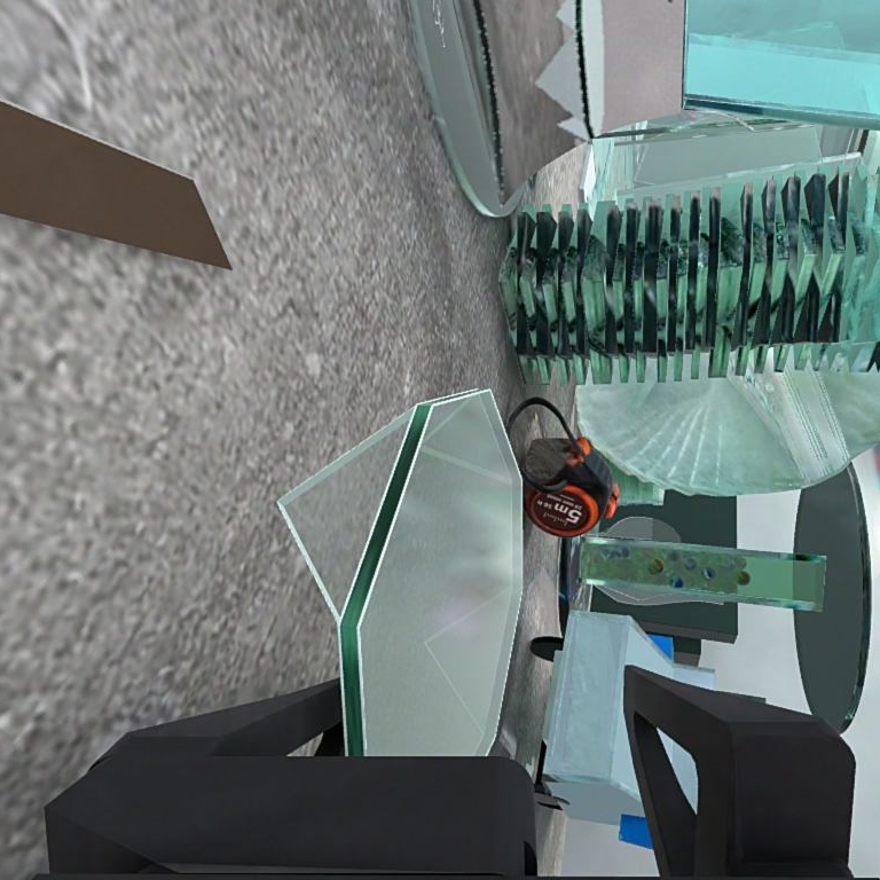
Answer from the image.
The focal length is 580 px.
Looking at the image, how far left or right of the fingertips is pixel x=735, y=335? right: 14.2 cm
Which way and how far, on each of its three axes, should the hand travel to reach pixel x=834, y=426? right: 27.0 cm / up: 4.5 cm / forward: 32.1 cm
Compute the up-down displacement of pixel x=735, y=335 from the gripper's pointing axis in the end effector's frame. up: 11.3 cm
camera to pixel x=735, y=335 distance pls around 36.1 cm
